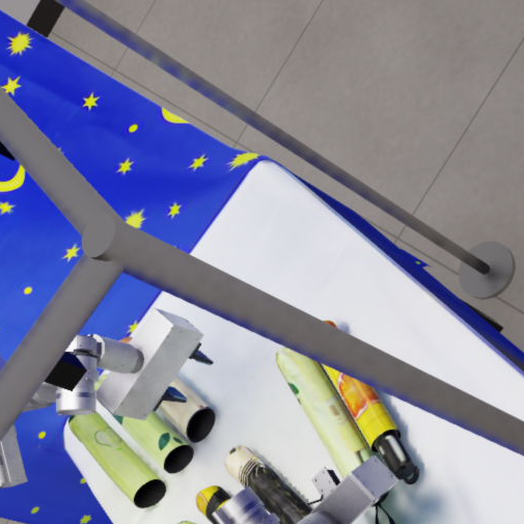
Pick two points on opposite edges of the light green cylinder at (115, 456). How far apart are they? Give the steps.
Actual size: about 5.6 cm
Opposite edges: (102, 469), (128, 445)
Size in the image = sqrt((128 - 102)^2 + (469 - 445)^2) = 35 px
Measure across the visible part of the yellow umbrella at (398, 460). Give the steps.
Actual size: about 7.6 cm
Opposite edges: (381, 433), (413, 483)
Size in the image = sqrt((413 - 381)^2 + (483 - 433)^2) = 59 px
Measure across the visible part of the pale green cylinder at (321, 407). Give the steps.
Actual size: about 5.1 cm
Opposite edges: (307, 416), (339, 397)
Size in the image = sqrt((339 - 307)^2 + (416 - 397)^2) = 37 px
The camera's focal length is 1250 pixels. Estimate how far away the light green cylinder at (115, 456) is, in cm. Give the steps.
Depth = focal length * actual size / size in the image = 1250 * 5.6 / 35 = 200.0 cm
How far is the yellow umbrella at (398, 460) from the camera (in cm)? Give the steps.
Depth = focal length * actual size / size in the image = 1250 * 7.6 / 59 = 161.0 cm
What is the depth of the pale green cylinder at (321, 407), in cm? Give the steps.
Depth = focal length * actual size / size in the image = 1250 * 5.1 / 37 = 172.3 cm
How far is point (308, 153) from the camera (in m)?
2.081
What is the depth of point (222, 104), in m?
1.936
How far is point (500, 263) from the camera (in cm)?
249.2
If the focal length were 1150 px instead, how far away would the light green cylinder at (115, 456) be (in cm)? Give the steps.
Depth = focal length * actual size / size in the image = 1150 * 5.6 / 35 = 184.0 cm
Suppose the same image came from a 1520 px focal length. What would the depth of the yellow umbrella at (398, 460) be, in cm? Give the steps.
Depth = focal length * actual size / size in the image = 1520 * 7.6 / 59 = 195.8 cm
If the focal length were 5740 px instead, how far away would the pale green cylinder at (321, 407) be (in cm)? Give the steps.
Depth = focal length * actual size / size in the image = 5740 * 5.1 / 37 = 791.2 cm
